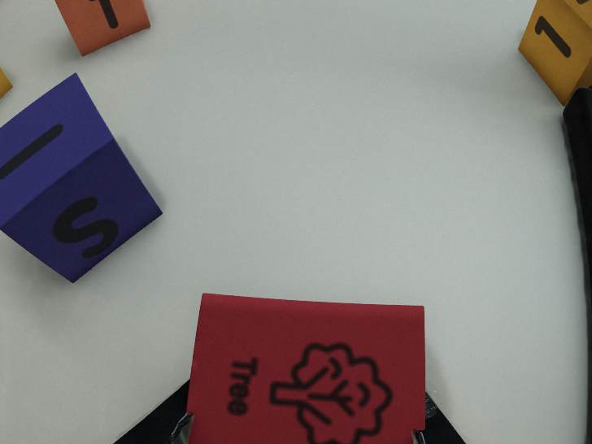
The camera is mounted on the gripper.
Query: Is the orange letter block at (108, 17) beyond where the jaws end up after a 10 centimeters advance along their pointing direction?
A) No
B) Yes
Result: B
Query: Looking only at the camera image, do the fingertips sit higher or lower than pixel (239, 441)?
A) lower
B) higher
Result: B
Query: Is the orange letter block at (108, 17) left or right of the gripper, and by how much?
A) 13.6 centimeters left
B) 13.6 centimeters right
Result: A
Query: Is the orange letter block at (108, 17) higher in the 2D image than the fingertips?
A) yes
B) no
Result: A
